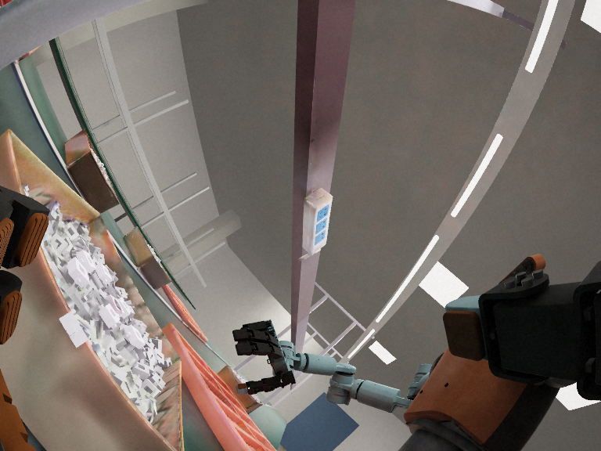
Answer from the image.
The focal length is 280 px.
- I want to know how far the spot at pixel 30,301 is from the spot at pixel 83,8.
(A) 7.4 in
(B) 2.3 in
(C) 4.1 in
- (A) 7.4 in
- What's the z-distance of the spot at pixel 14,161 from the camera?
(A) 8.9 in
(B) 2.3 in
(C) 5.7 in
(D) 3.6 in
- (D) 3.6 in
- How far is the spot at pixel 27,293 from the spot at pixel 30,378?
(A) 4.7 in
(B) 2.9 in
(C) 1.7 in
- (C) 1.7 in
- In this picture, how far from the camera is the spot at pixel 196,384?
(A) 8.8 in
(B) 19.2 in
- (B) 19.2 in
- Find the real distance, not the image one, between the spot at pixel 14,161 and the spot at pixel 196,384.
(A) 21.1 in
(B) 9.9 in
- (A) 21.1 in
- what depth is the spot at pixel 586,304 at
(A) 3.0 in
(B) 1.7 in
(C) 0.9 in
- (B) 1.7 in
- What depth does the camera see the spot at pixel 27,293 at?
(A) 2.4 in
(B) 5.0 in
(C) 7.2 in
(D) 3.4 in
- (D) 3.4 in
